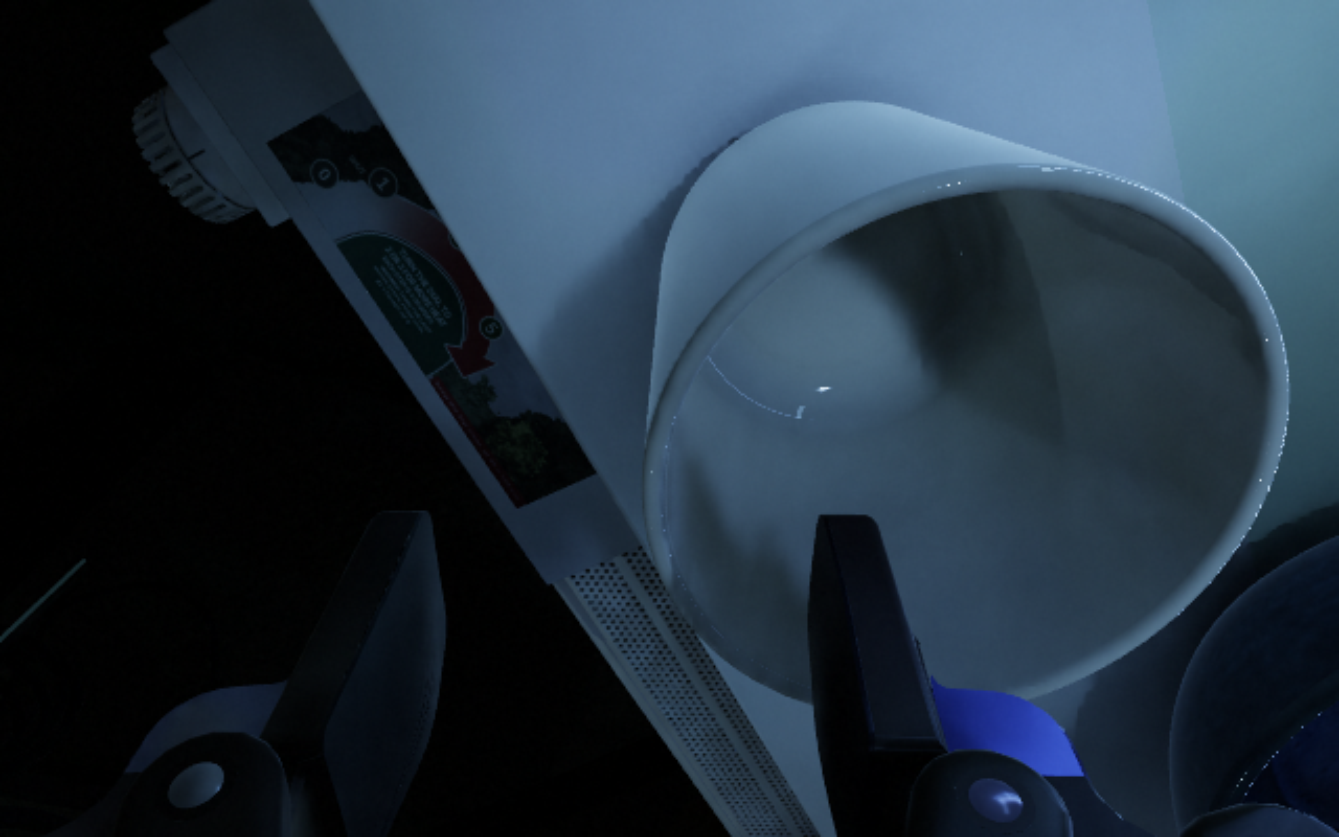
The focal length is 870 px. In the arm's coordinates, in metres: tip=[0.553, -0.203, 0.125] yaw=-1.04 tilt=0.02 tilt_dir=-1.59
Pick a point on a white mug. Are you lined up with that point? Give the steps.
White mug: pixel (1124, 367)
Going straight down, the gripper lands at: (637, 272)
Gap right in the image ≈ 0.086 m
Gap up in the image ≈ 0.005 m (as if seen from straight overhead; perspective puts the point's pixel below the landing spot)
Image right, in the arm's axes = (cos(yaw), sin(yaw)) = (cos(-1.04), sin(-1.04)) = (0.506, -0.862)
Image up, in the arm's axes = (-sin(yaw), cos(yaw)) = (0.862, 0.506)
Move = gap right × image right + gap up × image up = 0.086 × (0.506, -0.862) + 0.005 × (0.862, 0.506) = (0.048, -0.072) m
Goal = tip + move = (0.553, -0.203) + (0.048, -0.072) = (0.601, -0.275) m
Distance to move = √(0.048² + (-0.072)²) = 0.087 m
Lined up (within 0.02 m)? 0.087 ≥ 0.02, so no
